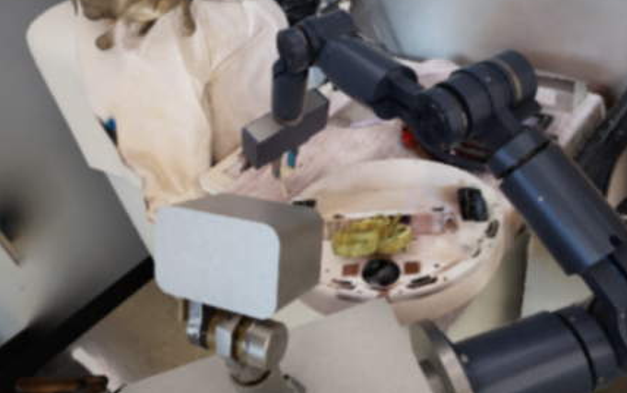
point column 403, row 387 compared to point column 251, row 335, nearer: point column 251, row 335
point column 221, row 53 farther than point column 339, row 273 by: 43.6 cm
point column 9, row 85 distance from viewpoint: 157.9 cm
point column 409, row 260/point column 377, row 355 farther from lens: point column 409, row 260
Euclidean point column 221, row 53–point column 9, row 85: 79.9 cm
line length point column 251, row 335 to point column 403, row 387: 17.4 cm
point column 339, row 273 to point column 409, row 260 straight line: 9.9 cm
